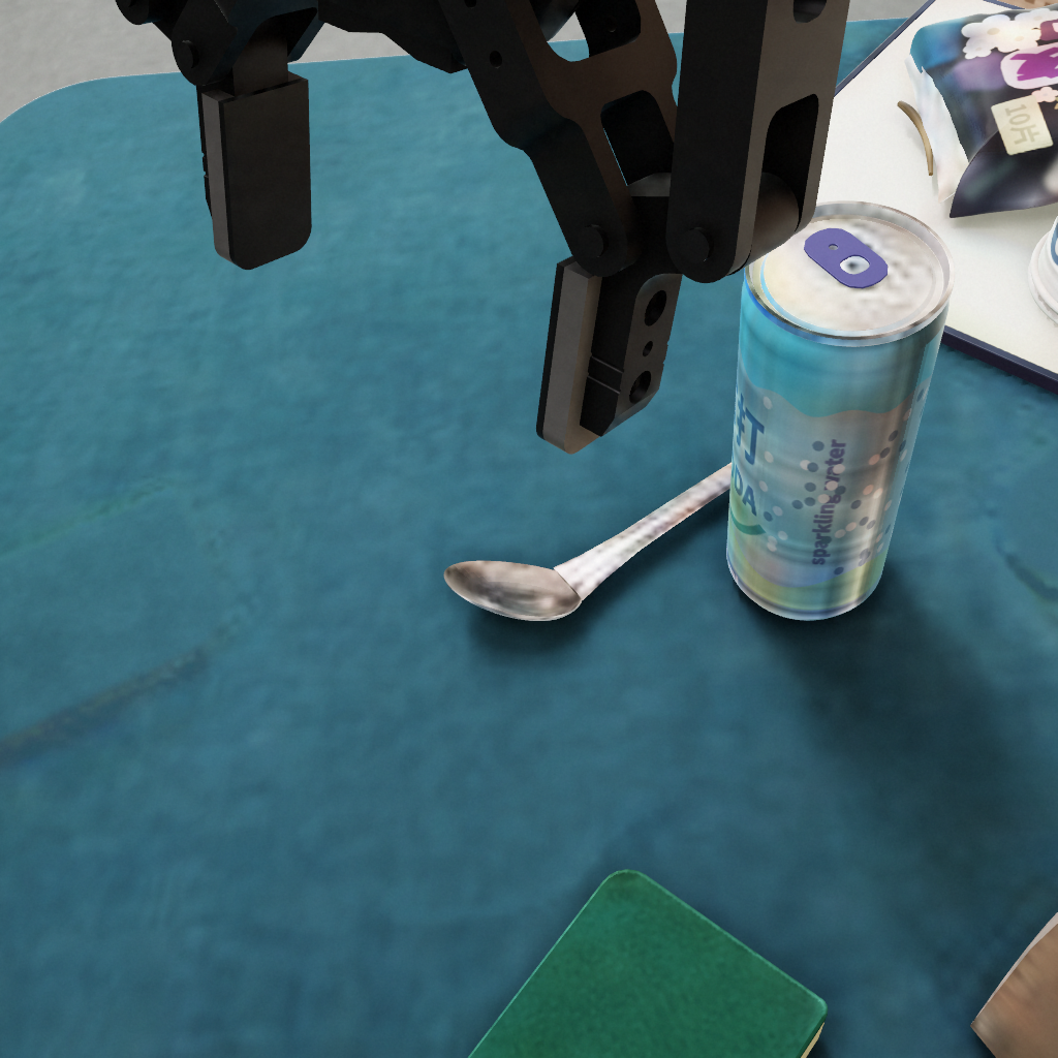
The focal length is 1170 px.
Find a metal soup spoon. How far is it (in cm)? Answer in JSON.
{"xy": [516, 590], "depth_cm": 42.1}
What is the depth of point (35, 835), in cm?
38.8
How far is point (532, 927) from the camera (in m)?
0.353
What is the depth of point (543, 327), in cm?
50.3
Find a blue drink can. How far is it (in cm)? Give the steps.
Position in the image: (815, 356)
Edge pixels: (735, 386), (917, 432)
Apparent size = sqrt((917 - 735)^2 + (432 - 386)^2) = 188 px
Real size ≈ 5.3 cm
Distance = focal length * real size / apparent size = 1170 * 5.3 / 188 = 33.0 cm
